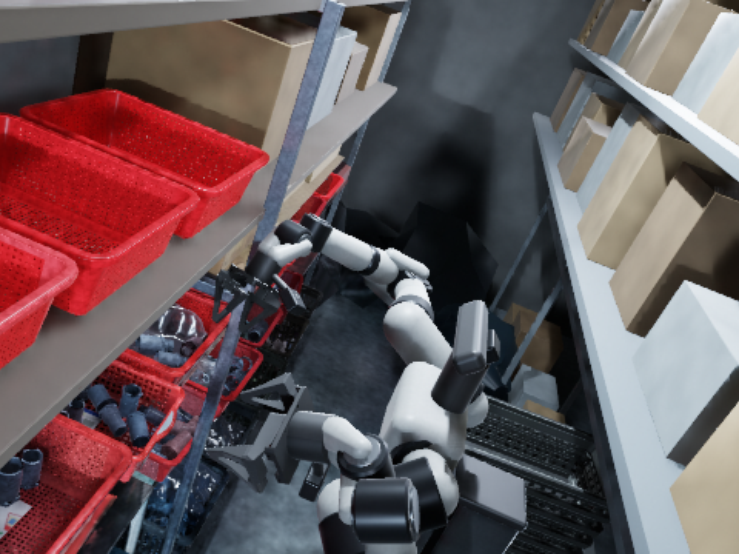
The grey steel rack at x=317, y=62 sits 1149 millimeters from the camera.
The range from the camera to the basket at x=102, y=117 is 1204 millimeters.
A string stretched from the grey steel rack at x=317, y=62 to the point at x=162, y=357 would measure 634 millimeters.
How much farther the grey fitting at x=137, y=439 is than the point at x=405, y=527 from the camera: 533 millimeters.
The image puts the point at x=31, y=208 at a depth of 960 millimeters.
In camera coordinates, the point at x=302, y=307 has a depth of 1134 millimeters.
The z-distance from the camera to the point at x=461, y=439 is 971 millimeters.
